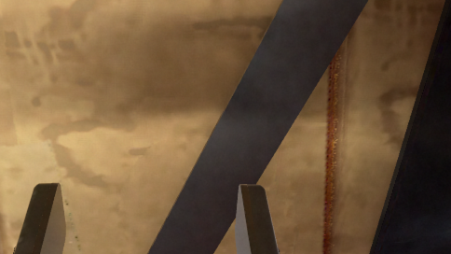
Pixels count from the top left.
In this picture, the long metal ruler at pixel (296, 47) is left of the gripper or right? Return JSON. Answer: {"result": "right"}
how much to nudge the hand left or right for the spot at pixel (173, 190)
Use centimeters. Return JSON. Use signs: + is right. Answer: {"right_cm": 0.7}
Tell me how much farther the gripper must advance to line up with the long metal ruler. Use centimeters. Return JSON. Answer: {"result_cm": 4.6}
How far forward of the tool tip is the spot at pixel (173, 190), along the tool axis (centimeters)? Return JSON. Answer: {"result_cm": 4.1}
